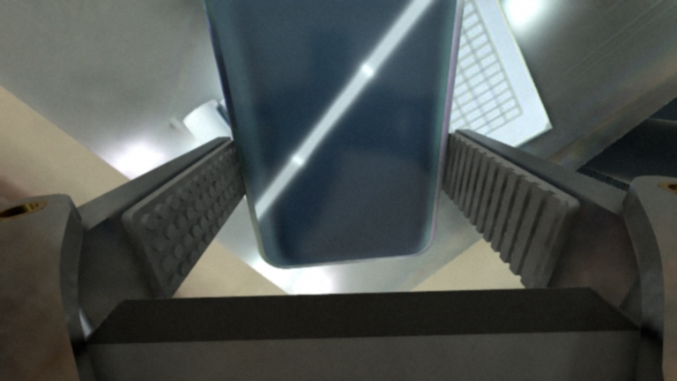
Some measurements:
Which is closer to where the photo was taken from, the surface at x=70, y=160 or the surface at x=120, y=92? The surface at x=120, y=92.
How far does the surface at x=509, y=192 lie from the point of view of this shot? About 0.061 m.
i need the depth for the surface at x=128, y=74 About 0.291 m.
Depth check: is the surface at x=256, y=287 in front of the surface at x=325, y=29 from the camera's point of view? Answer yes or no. No.
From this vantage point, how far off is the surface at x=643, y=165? About 0.553 m.
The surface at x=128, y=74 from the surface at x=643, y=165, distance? About 0.921 m.
